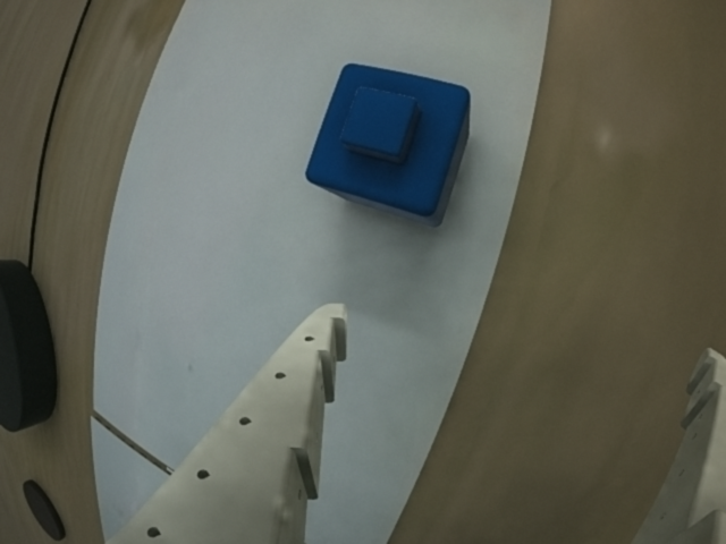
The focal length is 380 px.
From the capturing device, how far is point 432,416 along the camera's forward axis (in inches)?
5.82

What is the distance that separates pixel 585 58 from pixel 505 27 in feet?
0.127

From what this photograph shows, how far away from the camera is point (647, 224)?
125 mm

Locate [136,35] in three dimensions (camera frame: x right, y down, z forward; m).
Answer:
(-0.156, -0.163, 0.190)

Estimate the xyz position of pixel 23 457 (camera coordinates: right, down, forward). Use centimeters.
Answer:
(-37.7, 20.6, 25.9)

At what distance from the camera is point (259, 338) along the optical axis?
167 millimetres

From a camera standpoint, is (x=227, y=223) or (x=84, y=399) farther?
(x=84, y=399)

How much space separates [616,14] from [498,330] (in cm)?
16.2

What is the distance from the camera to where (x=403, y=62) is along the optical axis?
0.146 m

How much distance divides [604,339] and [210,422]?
0.630ft

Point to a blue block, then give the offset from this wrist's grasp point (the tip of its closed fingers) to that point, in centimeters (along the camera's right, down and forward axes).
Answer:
[419,129], offset (0.4, -4.9, 2.1)

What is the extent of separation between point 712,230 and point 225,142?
233mm

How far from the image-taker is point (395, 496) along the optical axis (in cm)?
15.3

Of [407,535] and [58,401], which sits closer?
[407,535]

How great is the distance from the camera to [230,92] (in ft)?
0.549

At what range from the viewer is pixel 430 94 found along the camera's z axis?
0.101 meters

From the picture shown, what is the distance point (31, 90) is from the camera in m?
0.232

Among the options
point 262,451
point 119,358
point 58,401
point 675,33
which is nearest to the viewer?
point 262,451
